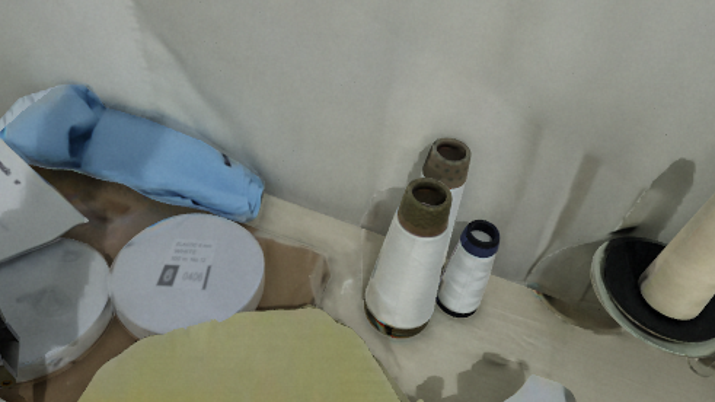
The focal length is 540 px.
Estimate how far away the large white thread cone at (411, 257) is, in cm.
52.3
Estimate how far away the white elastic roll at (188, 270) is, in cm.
51.6
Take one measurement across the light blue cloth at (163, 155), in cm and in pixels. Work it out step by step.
Actual size ≈ 36.1 cm
Opposite edges: (7, 110), (264, 184)
Size in pixels = sqrt((264 - 7)^2 + (184 - 110)^2) = 267 px
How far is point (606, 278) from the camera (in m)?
0.486
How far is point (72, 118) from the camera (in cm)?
66.1
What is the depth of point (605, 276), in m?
0.490
